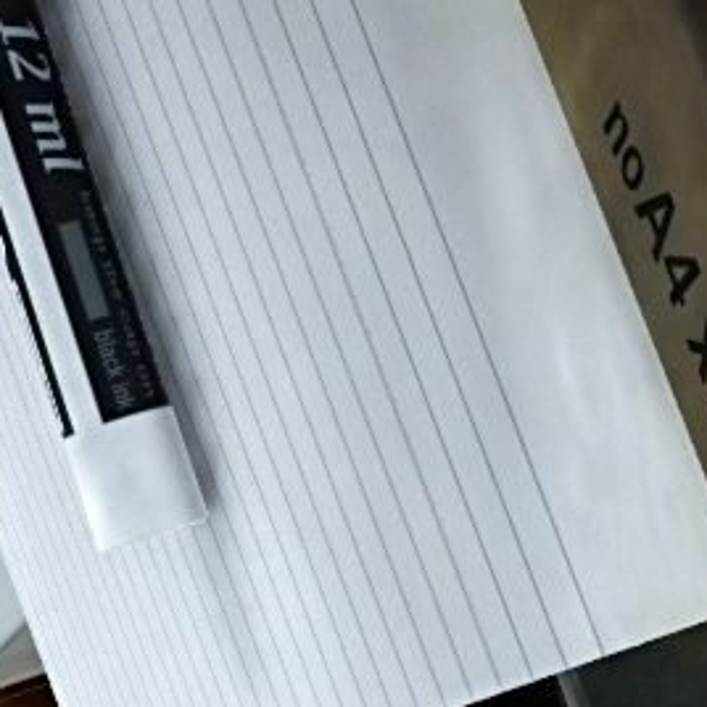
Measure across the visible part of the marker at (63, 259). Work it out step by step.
Physical size: about 1.6 cm
Edge pixels: (10, 277), (115, 242)
Size in the image = sqrt((115 - 10)^2 + (277 - 242)^2) = 111 px
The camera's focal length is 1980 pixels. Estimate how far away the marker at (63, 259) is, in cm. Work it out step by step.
Depth = focal length * physical size / size in the image = 1980 * 1.6 / 111 = 28.5 cm
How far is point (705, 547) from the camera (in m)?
0.181
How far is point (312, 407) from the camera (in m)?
0.253
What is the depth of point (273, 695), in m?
0.303
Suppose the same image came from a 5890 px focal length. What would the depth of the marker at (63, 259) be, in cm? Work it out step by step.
Depth = focal length * physical size / size in the image = 5890 * 1.6 / 111 = 84.9 cm
